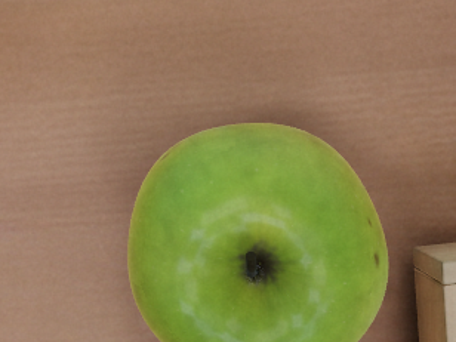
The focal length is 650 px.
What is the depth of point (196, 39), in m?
0.23
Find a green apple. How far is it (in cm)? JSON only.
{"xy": [259, 210], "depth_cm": 16.2}
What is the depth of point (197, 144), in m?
0.18
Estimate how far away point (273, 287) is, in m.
0.17
